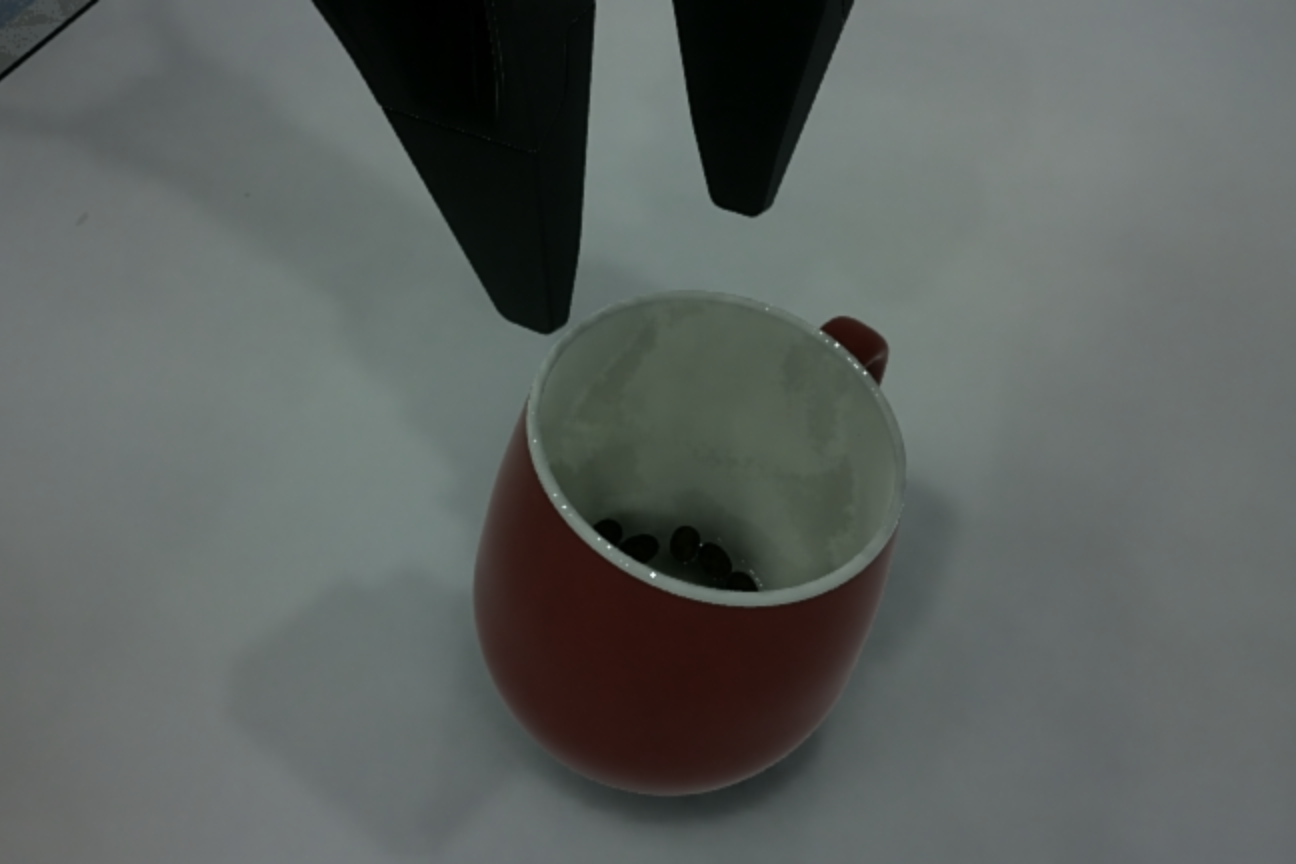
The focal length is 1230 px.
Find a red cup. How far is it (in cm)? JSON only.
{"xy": [711, 577], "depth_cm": 32.6}
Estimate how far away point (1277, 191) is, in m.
0.503
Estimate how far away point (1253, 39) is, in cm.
57.9
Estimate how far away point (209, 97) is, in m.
0.427
